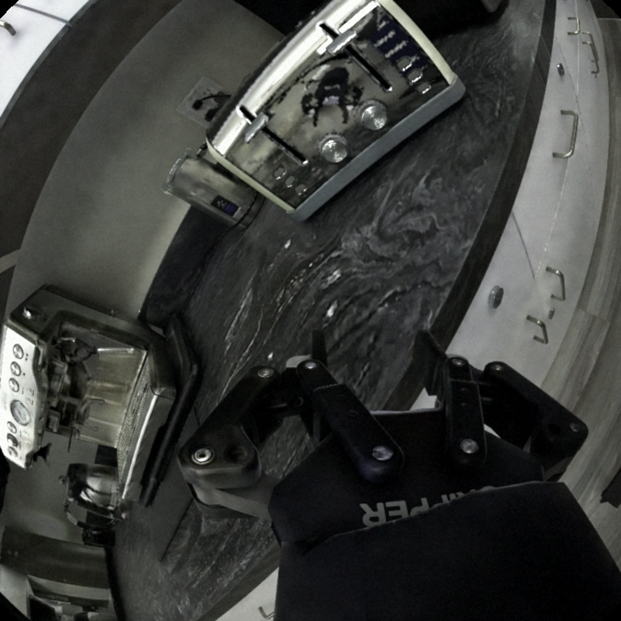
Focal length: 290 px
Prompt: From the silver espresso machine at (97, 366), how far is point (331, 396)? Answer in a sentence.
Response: That's roughly 22.7 in.

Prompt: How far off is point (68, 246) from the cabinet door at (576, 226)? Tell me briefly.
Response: Close to 43.0 in.

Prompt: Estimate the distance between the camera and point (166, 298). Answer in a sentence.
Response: The camera is 25.7 in from point (166, 298).

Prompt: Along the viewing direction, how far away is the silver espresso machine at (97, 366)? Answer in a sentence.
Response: The camera is 18.5 in from the silver espresso machine at (97, 366).

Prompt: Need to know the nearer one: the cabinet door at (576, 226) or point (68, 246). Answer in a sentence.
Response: The cabinet door at (576, 226) is closest.

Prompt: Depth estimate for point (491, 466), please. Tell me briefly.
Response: 2.5 in or so.

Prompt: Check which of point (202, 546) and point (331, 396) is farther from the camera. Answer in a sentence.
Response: That would be point (202, 546).

